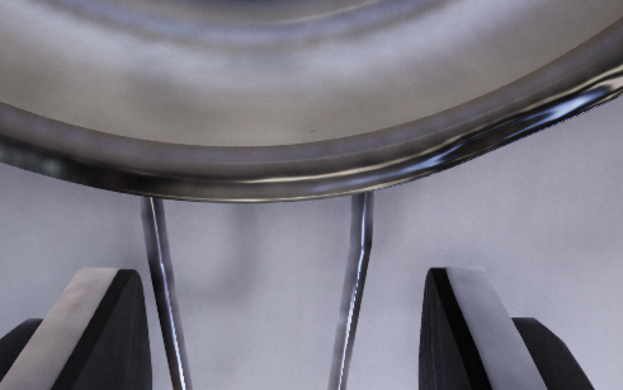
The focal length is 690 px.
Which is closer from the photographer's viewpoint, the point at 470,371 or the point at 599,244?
the point at 470,371

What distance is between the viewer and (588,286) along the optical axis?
0.341 ft

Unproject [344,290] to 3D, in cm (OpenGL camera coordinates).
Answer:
(0.3, -1.0, -7.1)

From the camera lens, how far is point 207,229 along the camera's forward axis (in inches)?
3.82

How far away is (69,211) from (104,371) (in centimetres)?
3.3

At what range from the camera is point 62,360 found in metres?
0.064

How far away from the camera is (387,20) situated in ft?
0.242

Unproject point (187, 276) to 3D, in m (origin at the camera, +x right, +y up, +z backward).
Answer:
(-0.019, -0.012, -0.102)

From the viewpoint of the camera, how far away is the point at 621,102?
0.279 feet

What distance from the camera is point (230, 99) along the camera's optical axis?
66 millimetres

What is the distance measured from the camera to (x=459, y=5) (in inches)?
2.77

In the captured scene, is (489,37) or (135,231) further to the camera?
(135,231)

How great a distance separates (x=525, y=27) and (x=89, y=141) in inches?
1.54

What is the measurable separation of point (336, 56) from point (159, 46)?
1.9cm

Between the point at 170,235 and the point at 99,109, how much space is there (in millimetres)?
39

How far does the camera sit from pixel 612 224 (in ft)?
0.317

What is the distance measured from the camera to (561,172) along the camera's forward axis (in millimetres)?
91

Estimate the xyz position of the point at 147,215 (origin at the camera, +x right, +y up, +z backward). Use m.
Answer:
(-0.015, -0.002, -0.063)

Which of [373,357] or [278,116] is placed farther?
[373,357]

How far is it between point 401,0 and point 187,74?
2.4 cm

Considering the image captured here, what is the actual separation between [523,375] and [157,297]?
36 millimetres
